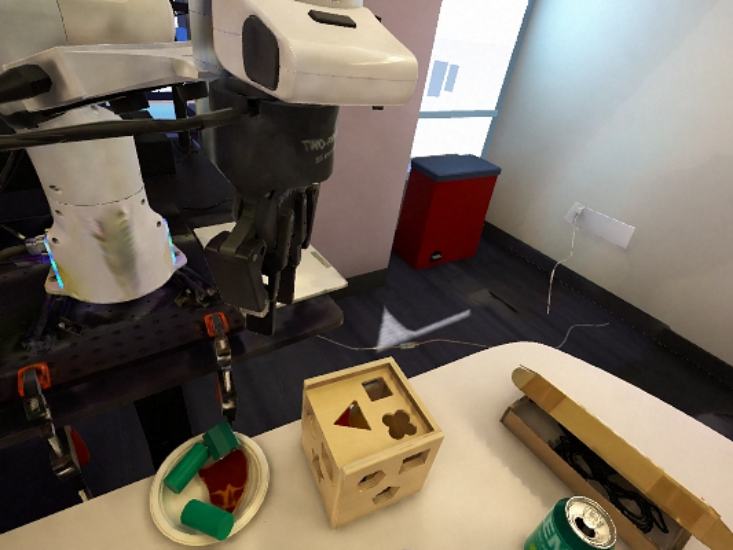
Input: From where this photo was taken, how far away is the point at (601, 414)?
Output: about 72.9 centimetres
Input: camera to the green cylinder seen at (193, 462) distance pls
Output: about 51.9 centimetres
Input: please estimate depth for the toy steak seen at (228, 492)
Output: about 50.8 centimetres
